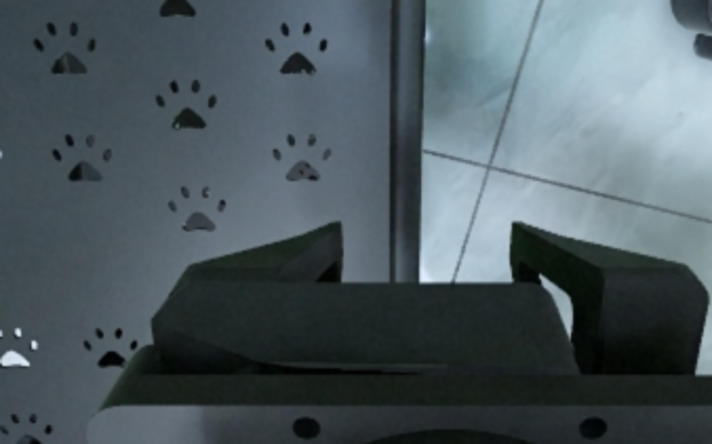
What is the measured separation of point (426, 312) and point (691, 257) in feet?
2.101

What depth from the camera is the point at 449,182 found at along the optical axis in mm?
615

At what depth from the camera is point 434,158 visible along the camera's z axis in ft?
1.986

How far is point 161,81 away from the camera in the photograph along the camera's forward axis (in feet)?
0.805

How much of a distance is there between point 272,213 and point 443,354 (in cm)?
18.4

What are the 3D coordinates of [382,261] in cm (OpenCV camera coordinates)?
(1.4, 1.6, 27.6)

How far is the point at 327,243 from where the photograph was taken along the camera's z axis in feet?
0.525

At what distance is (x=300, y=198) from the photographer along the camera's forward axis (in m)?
0.264

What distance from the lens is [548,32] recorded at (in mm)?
540

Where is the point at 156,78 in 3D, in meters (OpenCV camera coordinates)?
(-0.082, -0.062, 0.245)

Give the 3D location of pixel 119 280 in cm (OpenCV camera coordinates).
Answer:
(-10.8, 2.3, 28.7)

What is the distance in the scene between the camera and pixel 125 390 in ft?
0.298

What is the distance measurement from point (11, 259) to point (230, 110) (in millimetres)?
126

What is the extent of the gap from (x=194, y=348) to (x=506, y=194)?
549 mm

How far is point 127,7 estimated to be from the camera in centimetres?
23.3

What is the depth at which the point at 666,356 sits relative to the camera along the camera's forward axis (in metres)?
0.113

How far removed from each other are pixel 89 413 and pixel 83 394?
0.011m
